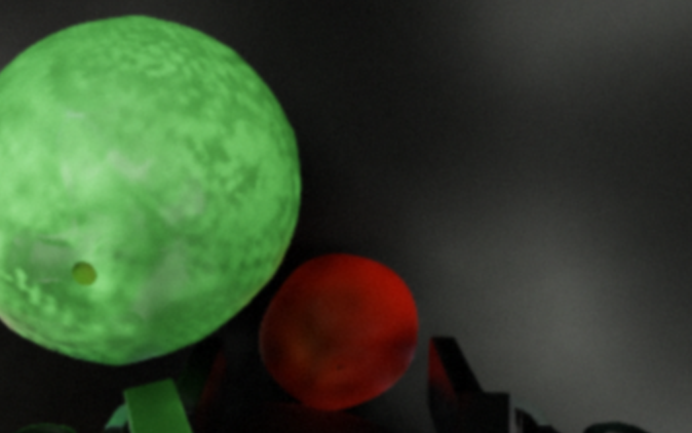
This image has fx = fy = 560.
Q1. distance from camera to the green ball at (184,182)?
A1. Roughly 0.098 metres.

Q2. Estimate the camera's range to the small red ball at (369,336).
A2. Roughly 0.151 metres.

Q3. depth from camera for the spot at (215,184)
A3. Roughly 0.101 metres.

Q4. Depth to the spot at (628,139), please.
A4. Roughly 0.168 metres.

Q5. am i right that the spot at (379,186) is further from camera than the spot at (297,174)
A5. Yes.

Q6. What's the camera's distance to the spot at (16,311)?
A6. Roughly 0.105 metres.

